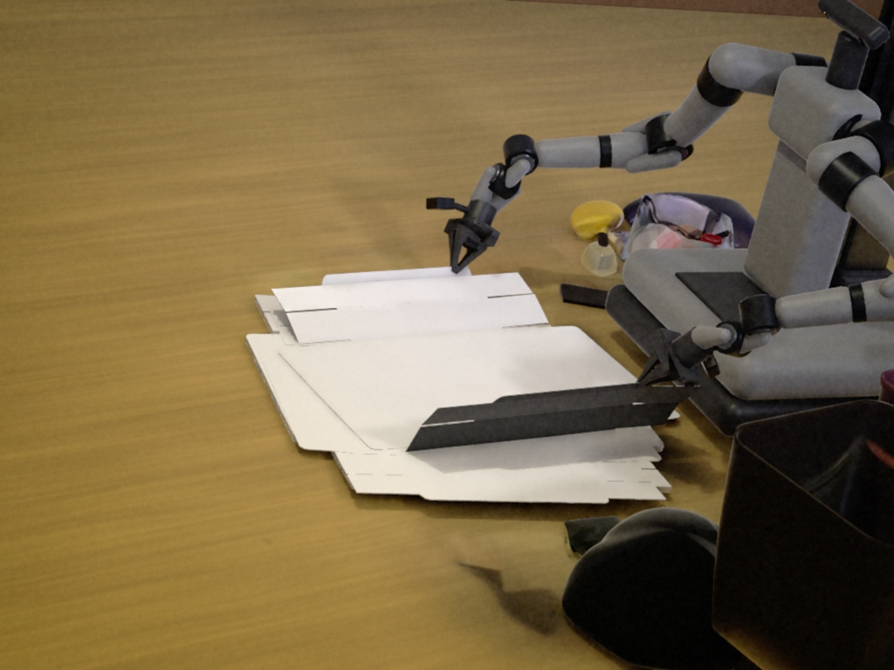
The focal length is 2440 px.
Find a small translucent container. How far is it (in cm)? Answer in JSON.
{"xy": [606, 262], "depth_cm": 490.2}
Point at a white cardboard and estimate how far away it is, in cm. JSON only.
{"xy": [431, 376], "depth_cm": 433.1}
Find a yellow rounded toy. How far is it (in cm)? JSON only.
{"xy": [583, 222], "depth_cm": 505.3}
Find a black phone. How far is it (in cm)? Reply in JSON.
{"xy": [573, 293], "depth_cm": 478.8}
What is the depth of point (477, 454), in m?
4.10
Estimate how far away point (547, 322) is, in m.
4.62
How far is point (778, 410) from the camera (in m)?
4.29
